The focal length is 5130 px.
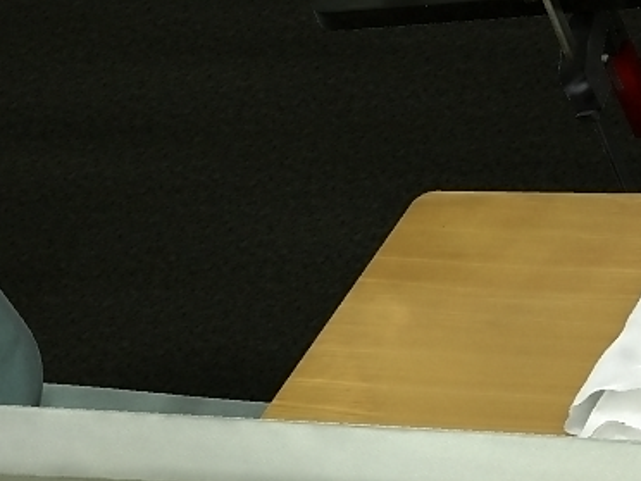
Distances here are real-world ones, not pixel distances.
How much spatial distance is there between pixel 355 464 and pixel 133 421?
159 mm

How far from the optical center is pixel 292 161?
4.960 m

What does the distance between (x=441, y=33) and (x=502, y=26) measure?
0.066 m

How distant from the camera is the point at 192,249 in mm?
4904

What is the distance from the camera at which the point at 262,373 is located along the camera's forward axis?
15.428ft

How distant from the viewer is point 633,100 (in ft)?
11.633

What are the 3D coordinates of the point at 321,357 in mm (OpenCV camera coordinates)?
(1, 76, 3341)

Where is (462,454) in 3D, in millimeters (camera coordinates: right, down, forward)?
(73, 110, 2648)

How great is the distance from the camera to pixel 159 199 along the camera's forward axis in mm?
4992

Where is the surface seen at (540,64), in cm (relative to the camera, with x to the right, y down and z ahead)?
(21.1, -16.9, 493.5)

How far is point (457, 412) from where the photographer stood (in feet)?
10.623

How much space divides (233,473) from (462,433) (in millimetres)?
130

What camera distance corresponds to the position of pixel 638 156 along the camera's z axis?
475.6cm

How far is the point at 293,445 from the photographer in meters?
2.707

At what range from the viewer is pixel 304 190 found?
16.117ft

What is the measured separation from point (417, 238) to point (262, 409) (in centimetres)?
42.5
